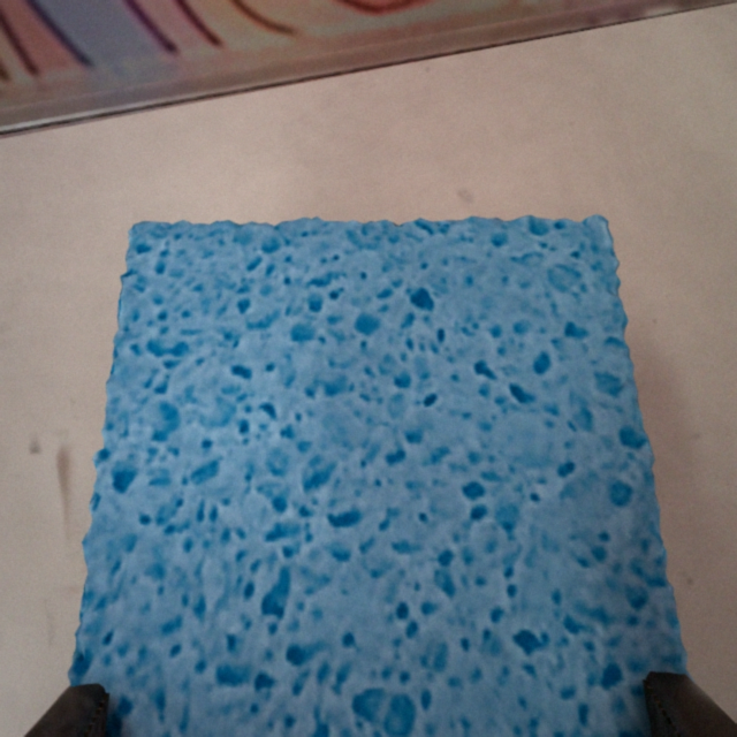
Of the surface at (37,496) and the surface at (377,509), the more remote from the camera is the surface at (37,496).
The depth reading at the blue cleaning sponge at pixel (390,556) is 94 millimetres.
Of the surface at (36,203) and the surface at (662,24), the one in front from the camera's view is the surface at (36,203).
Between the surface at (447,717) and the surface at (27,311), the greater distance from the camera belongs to the surface at (27,311).
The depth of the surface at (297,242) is 113 millimetres.
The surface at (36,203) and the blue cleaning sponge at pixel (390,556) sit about 164 millimetres from each other.
